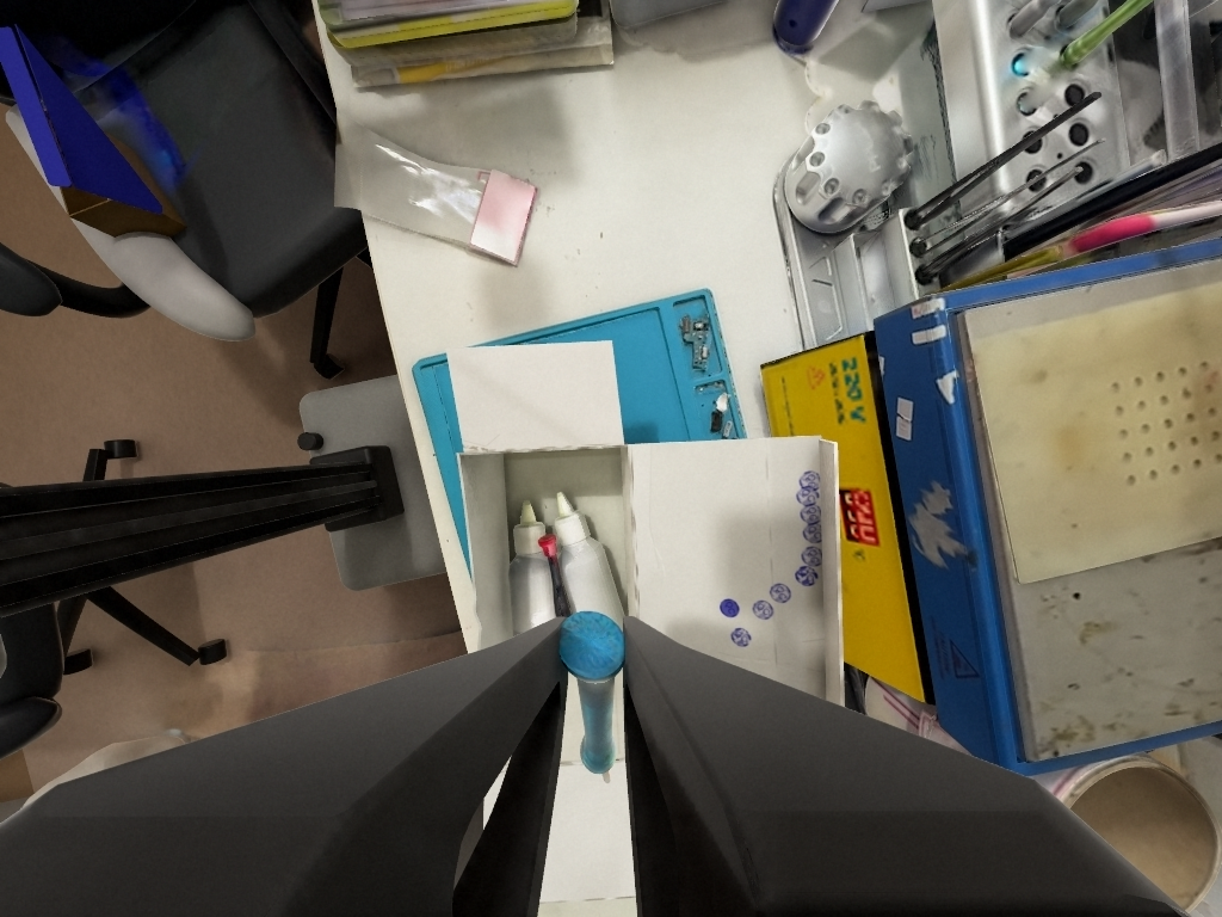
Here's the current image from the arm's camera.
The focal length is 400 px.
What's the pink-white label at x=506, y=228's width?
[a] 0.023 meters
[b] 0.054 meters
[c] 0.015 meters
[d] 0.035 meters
d
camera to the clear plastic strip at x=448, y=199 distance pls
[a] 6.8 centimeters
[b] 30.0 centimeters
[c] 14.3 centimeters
b
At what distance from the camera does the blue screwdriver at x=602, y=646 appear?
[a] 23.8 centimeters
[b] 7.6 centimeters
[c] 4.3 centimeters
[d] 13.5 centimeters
b
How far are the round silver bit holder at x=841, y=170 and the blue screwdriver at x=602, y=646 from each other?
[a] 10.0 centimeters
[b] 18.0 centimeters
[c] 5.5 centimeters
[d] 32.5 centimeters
d
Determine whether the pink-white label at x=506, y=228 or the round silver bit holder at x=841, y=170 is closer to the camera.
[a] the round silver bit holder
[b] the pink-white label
a
